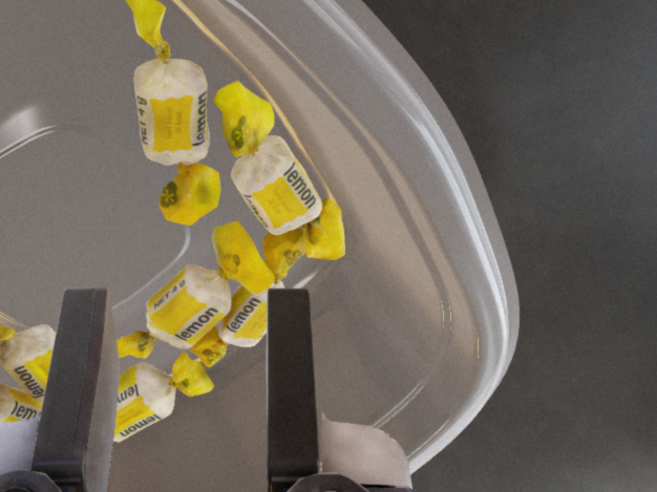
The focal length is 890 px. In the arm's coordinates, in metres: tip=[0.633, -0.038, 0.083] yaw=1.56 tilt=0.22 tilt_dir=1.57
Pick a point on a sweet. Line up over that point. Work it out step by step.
Sweet: pixel (192, 194)
Going straight down, the gripper lands at: (146, 142)
Gap right in the picture: about 0.009 m
Gap up in the picture: about -0.016 m
Picture right, in the arm's axes = (cos(yaw), sin(yaw)) = (cos(1.56), sin(1.56)) = (0.011, 1.000)
Picture up, in the arm's axes = (-sin(yaw), cos(yaw)) = (-1.000, 0.011)
Move = gap right * picture right + gap up * picture up = 0.009 * (0.011, 1.000) + (-0.016) * (-1.000, 0.011) = (0.016, 0.009) m
Goal = tip + move = (0.633, -0.038) + (0.016, 0.009) = (0.649, -0.029) m
Distance to move = sqrt(0.016^2 + 0.009^2) = 0.018 m
Lined up before moving (within 0.02 m)? 0.018 < 0.02, so yes
